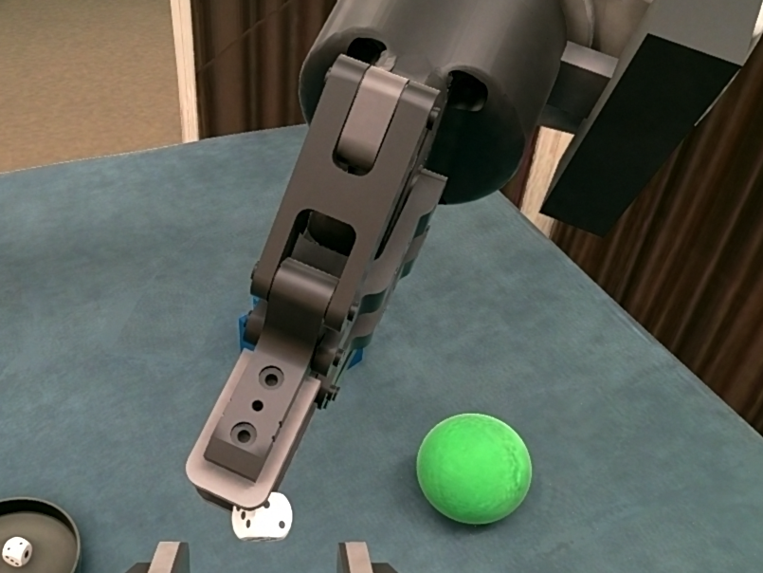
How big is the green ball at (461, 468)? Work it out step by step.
Real span ≈ 6.4 cm
Edges: (417, 468), (531, 468)
Span in pixels = 531 − 417 = 114 px
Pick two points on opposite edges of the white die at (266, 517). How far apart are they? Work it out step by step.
Real span ≈ 1.6 cm
Edges: (232, 517), (291, 517)
Span in pixels = 291 − 232 = 59 px
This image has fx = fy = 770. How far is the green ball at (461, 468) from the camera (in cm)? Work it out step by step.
Depth = focal length × real span ÷ span in pixels = 770 × 6.4 ÷ 114 = 43.2 cm
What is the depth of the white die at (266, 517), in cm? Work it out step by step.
Depth = focal length × real span ÷ span in pixels = 770 × 1.6 ÷ 59 = 20.9 cm
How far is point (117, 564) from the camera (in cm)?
43.8
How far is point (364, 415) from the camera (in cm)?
52.3
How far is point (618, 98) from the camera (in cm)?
22.2
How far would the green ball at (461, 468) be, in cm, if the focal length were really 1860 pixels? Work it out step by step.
Depth = focal length × real span ÷ span in pixels = 1860 × 6.4 ÷ 114 = 104.4 cm
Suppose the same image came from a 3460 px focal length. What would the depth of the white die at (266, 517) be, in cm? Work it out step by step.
Depth = focal length × real span ÷ span in pixels = 3460 × 1.6 ÷ 59 = 93.8 cm
